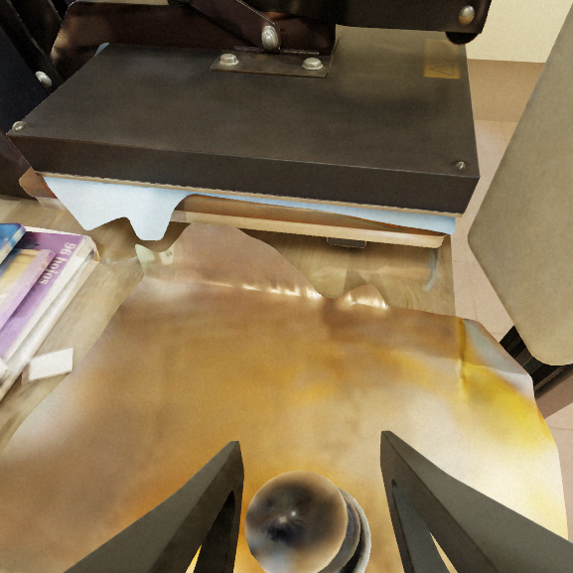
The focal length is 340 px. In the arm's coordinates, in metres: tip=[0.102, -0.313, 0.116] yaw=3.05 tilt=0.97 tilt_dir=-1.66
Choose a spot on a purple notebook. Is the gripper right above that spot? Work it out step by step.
Purple notebook: pixel (54, 280)
Where the gripper would land: (318, 501)
Error right in the picture ≈ -0.233 m
Error up in the picture ≈ 0.202 m
Picture right, in the arm's axes = (cos(yaw), sin(yaw)) = (cos(3.05), sin(3.05)) = (-0.996, 0.091)
Picture up, in the arm's axes = (-sin(yaw), cos(yaw)) = (-0.091, -0.996)
Move = error right * picture right + error up * picture up = -0.233 * (-0.996, 0.091) + 0.202 * (-0.091, -0.996) = (0.214, -0.222) m
Goal = tip + move = (0.102, -0.313) + (0.214, -0.222) = (0.316, -0.535) m
Length of the move = sqrt(0.214^2 + (-0.222)^2) = 0.308 m
Lined up (within 0.02 m)? 0.308 >= 0.02, so no
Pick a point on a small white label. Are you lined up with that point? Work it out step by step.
Small white label: pixel (33, 371)
Where the gripper would land: (318, 501)
Error right in the picture ≈ -0.238 m
Error up in the picture ≈ 0.119 m
Picture right, in the arm's axes = (cos(yaw), sin(yaw)) = (cos(3.05), sin(3.05)) = (-0.996, 0.091)
Picture up, in the arm's axes = (-sin(yaw), cos(yaw)) = (-0.091, -0.996)
Move = error right * picture right + error up * picture up = -0.238 * (-0.996, 0.091) + 0.119 * (-0.091, -0.996) = (0.226, -0.140) m
Goal = tip + move = (0.102, -0.313) + (0.226, -0.140) = (0.328, -0.453) m
Length of the move = sqrt(0.226^2 + (-0.140)^2) = 0.266 m
Lined up (within 0.02 m)? 0.266 >= 0.02, so no
